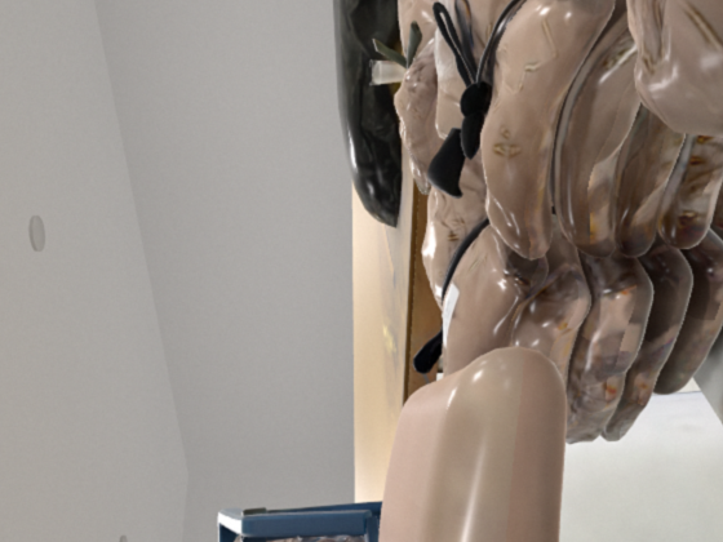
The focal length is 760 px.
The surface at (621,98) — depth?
34.5 centimeters
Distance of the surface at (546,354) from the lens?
41.0 centimeters
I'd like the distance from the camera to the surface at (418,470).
20.3 centimeters
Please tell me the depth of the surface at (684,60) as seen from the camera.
19.5 centimeters
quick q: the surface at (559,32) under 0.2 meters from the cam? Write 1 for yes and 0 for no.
0
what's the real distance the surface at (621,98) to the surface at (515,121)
4.9 centimeters
